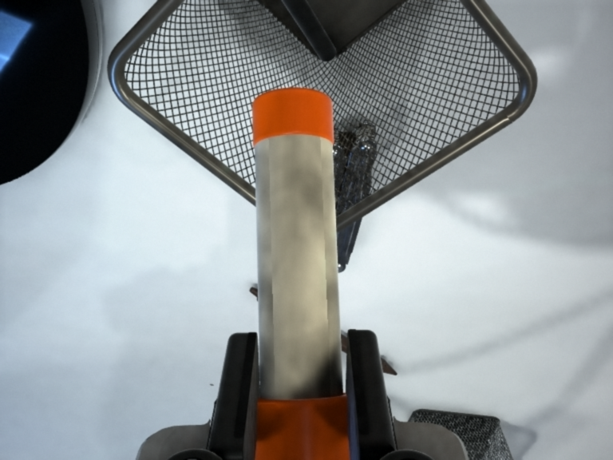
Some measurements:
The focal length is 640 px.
Input: Between the mesh pen holder at (x=334, y=20) and pixel (x=101, y=233), what's closest to the camera?
Output: The mesh pen holder at (x=334, y=20)
Input: Guess how far pixel (x=388, y=3) is from the lens.
Output: 280 mm
Input: Estimate the distance between the camera and pixel (x=57, y=40).
Output: 280 mm
